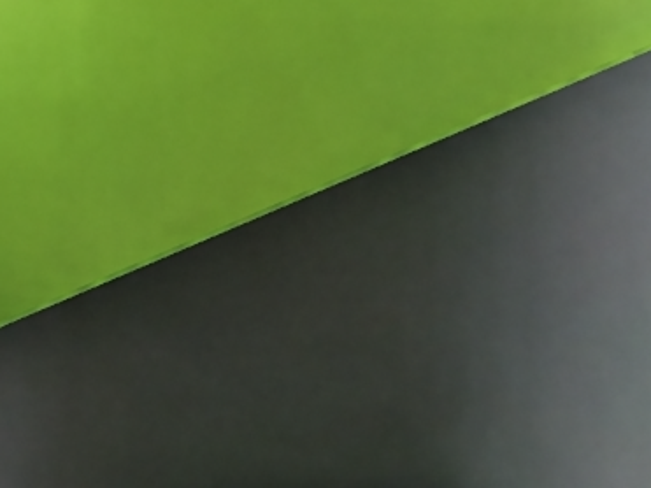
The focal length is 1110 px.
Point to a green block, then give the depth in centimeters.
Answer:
(214, 32), 6.7 centimeters

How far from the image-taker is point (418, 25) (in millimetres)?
67

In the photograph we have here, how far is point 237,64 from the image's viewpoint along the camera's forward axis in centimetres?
6.7

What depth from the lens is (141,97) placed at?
2.63 inches

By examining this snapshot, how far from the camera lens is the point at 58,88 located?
67 millimetres

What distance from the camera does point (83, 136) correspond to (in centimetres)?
6.7

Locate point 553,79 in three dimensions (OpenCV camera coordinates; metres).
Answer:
(0.014, -0.010, 0.068)

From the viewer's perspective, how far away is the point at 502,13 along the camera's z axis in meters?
0.07

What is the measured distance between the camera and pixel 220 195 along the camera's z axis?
2.66 inches

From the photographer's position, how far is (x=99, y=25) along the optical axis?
2.61 inches
